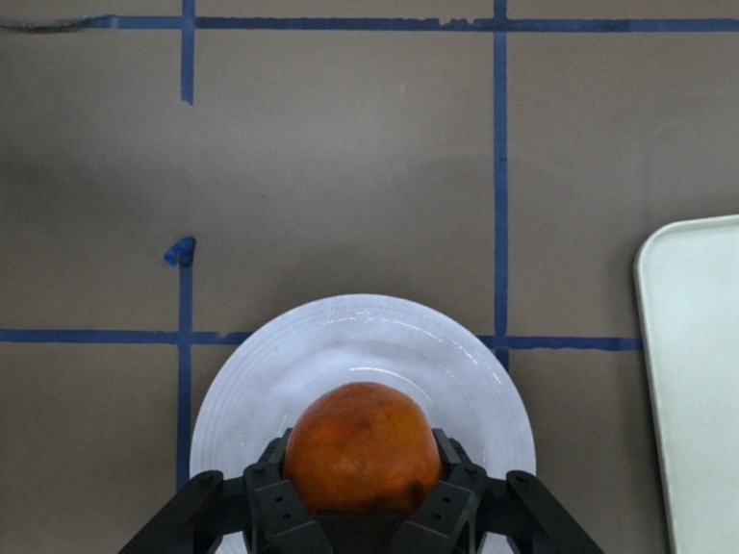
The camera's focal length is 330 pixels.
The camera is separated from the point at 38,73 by 255 millimetres.
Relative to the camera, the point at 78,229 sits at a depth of 253 millimetres.
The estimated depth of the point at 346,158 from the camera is 253 millimetres.
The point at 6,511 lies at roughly 250 millimetres from the camera.
